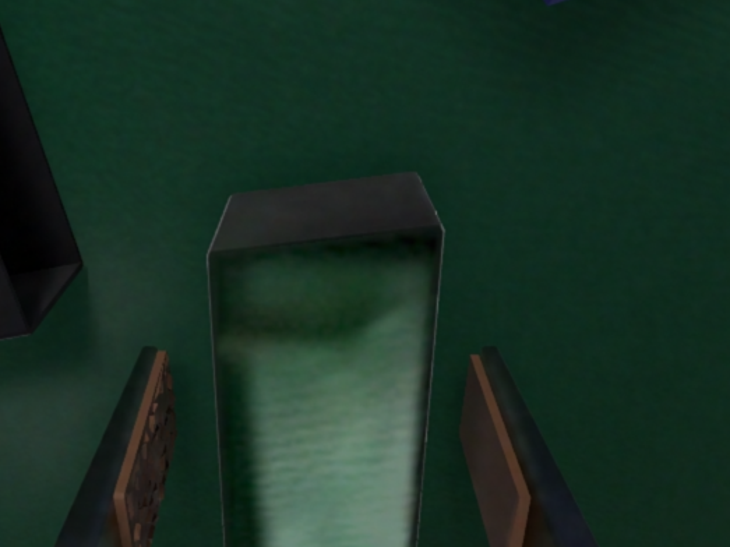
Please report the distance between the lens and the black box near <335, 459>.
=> 15.4 cm.
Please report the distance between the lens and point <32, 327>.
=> 14.1 cm.
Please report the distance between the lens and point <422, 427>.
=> 15.2 cm.
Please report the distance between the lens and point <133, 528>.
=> 13.1 cm.
